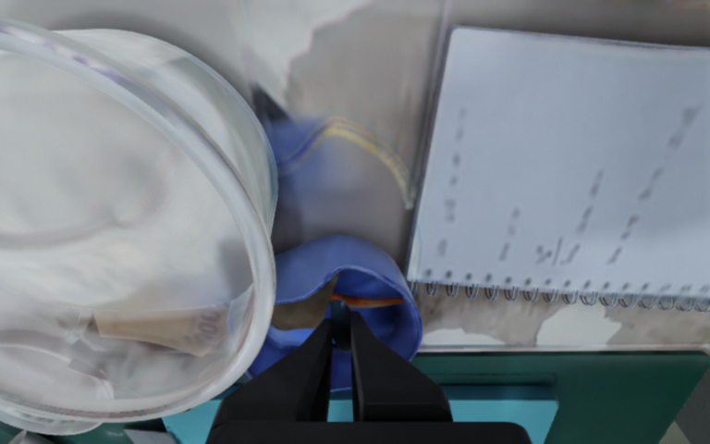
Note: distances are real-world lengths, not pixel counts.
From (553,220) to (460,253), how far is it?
0.122 feet

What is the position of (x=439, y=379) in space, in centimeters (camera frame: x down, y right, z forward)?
(8.3, 4.5, 21.9)

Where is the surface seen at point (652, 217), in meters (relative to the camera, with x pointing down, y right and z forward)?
(-0.002, 0.115, 0.161)

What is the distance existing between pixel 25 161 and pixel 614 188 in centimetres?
19.3

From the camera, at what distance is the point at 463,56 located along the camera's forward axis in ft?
0.43

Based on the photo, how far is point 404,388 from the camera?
0.317ft

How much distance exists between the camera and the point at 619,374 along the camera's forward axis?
0.713ft

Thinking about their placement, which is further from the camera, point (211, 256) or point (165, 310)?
point (165, 310)

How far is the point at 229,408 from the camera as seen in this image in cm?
9.5

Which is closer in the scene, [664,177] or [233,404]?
[233,404]

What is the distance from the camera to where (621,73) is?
0.13 meters

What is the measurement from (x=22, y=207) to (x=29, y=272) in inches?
1.07

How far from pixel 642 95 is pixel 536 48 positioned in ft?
0.13

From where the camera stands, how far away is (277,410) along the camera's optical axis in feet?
0.31

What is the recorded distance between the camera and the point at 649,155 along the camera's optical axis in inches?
5.80

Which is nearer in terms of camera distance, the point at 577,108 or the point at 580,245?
the point at 577,108

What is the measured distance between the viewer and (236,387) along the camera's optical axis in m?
0.22

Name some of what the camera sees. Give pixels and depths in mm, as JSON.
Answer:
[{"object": "spiral notebook", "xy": [594, 123], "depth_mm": 141}]
